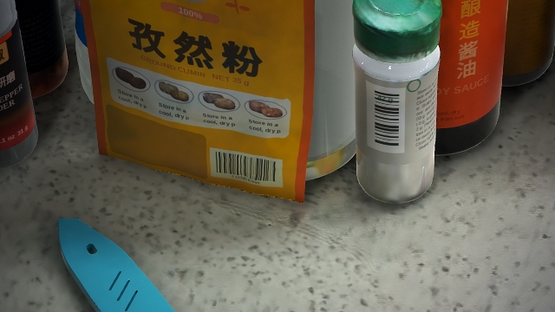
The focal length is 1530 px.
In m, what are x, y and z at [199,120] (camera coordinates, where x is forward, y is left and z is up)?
(0.754, 0.039, 0.018)

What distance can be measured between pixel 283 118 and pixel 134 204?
0.09 metres

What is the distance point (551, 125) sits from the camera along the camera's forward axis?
808 mm

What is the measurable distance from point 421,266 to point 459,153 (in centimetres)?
8.3

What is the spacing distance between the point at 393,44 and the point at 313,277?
12.1cm

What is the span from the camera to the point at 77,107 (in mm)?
832

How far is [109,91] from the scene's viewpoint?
768 millimetres

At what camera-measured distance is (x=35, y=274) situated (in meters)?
0.74

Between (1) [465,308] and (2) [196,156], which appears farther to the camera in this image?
(2) [196,156]

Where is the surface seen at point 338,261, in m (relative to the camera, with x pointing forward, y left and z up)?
(0.741, -0.030, -0.051)

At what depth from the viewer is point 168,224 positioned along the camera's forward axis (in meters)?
0.76

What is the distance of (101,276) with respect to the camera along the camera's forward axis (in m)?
0.73

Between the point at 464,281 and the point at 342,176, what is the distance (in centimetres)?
9.3

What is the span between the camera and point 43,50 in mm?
817

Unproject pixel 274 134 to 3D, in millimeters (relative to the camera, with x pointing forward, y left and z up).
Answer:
(747, 1, 10)

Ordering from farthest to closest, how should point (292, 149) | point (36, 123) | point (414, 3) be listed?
point (36, 123), point (292, 149), point (414, 3)

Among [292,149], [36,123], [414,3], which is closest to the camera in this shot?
[414,3]

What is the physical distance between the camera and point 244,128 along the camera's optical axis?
29.55 inches

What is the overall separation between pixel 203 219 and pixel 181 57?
0.288 feet

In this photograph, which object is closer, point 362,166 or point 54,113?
point 362,166

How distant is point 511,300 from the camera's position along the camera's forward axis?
718 mm

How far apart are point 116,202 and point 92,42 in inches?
3.27

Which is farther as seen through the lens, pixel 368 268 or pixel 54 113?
pixel 54 113
